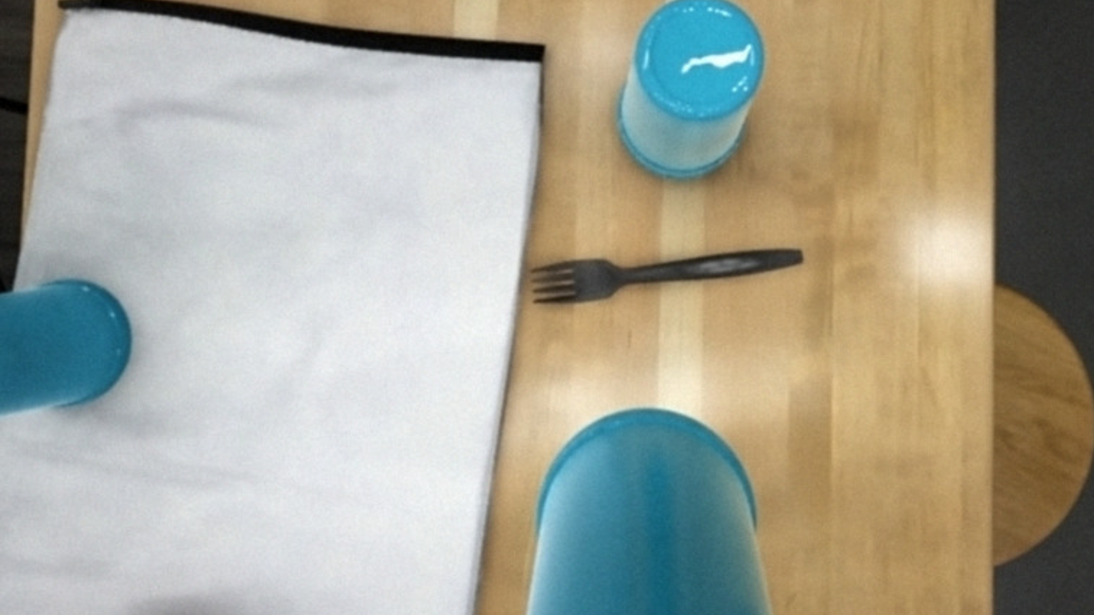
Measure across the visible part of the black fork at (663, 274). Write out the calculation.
Physical span ≈ 13.3 cm
Edges: (574, 281), (792, 266)
Span in pixels = √((792 - 574)² + (281 - 266)²) = 219 px
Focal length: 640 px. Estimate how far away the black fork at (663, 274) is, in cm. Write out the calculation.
Distance from the camera = focal length · physical span / span in pixels = 640 · 13.3 / 219 = 38.9 cm
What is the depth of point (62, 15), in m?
0.40
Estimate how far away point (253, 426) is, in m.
0.38
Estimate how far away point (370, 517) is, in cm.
38.2
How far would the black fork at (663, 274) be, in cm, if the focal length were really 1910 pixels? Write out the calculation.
Distance from the camera = focal length · physical span / span in pixels = 1910 · 13.3 / 219 = 116.0 cm
